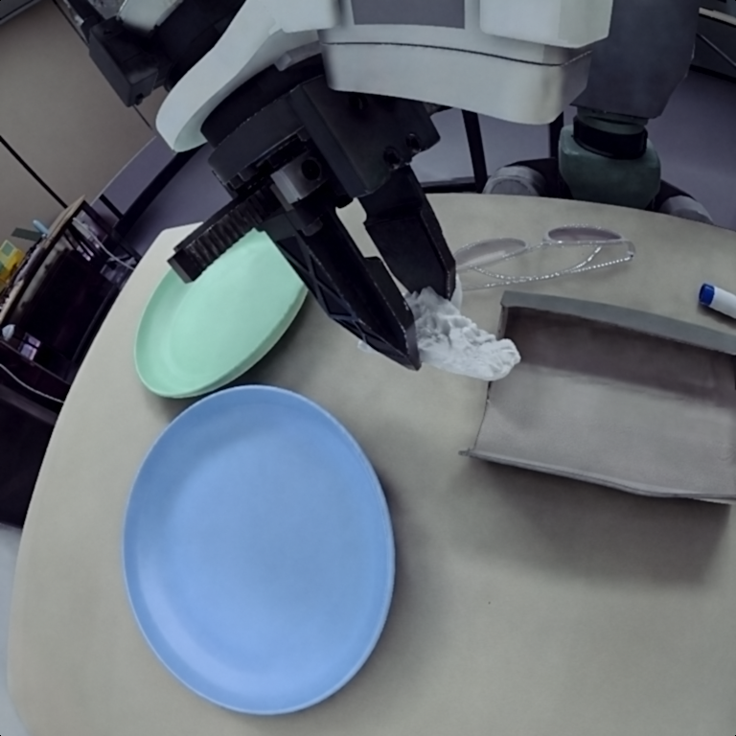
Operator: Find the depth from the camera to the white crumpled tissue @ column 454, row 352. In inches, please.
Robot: 4.8
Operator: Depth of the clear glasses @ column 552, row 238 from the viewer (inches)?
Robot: 7.7
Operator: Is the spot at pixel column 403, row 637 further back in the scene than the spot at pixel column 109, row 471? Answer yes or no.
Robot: no
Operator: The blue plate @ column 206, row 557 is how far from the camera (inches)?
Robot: 7.3
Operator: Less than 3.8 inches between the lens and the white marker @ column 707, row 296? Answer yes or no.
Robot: no
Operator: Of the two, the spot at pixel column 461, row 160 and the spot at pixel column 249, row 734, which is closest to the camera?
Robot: spot at pixel column 249, row 734
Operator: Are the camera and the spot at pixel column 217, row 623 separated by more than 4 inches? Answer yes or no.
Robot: yes
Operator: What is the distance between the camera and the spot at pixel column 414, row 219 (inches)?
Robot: 4.3
